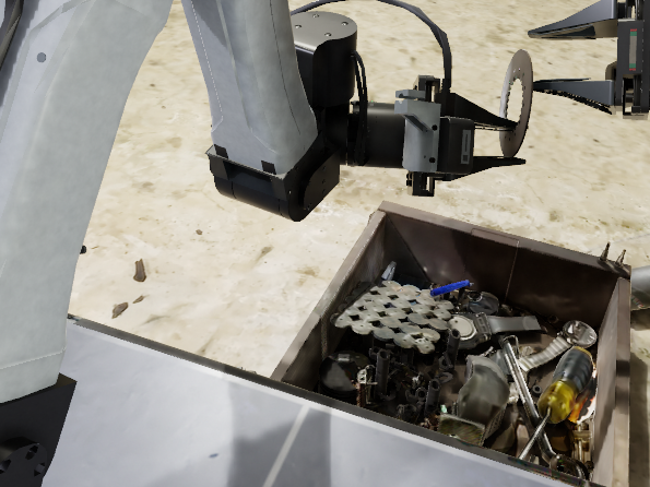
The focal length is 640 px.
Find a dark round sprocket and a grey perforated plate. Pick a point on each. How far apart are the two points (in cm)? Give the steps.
Dark round sprocket: pixel (523, 71), depth ≈ 54.9 cm
Grey perforated plate: pixel (417, 320), depth ≈ 66.9 cm
Gap across the image ≈ 25.9 cm
Depth gap = 66.9 − 54.9 = 12.0 cm
Distance = √(gap across the image² + depth gap²) = √(25.9² + 12.0²) = 28.5 cm
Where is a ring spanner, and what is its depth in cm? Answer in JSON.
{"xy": [521, 388], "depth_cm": 64.2}
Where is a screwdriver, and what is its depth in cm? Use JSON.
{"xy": [570, 375], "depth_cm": 64.8}
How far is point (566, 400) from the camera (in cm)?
61.5
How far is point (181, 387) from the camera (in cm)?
46.0
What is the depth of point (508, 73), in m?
0.60
